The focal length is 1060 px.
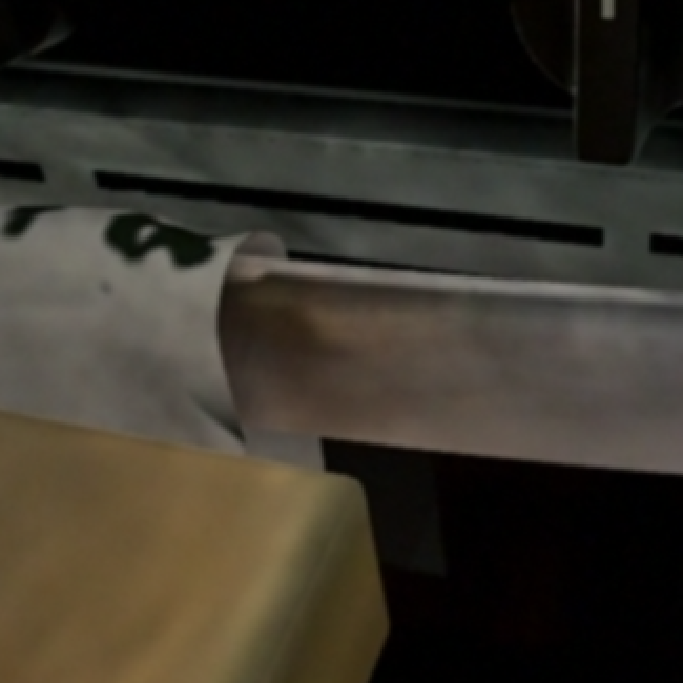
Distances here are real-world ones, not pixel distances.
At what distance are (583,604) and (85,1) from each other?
0.244m

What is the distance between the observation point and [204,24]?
0.255m

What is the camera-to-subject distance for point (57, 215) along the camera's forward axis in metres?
0.245

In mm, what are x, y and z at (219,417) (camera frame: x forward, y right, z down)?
(243, -26, 16)

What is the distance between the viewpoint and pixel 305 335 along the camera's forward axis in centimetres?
22.8

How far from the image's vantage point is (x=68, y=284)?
240 millimetres

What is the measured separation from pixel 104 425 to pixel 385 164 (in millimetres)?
91

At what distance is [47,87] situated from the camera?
29.9cm

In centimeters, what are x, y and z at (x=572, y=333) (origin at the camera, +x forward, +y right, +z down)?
(20.7, 4.6, -0.2)

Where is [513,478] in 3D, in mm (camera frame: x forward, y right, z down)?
(328, 54, 42)

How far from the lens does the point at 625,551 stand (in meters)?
0.333

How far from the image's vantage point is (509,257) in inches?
10.47

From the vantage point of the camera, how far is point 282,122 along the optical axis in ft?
0.883

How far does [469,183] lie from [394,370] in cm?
5.6

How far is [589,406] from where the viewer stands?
0.217m
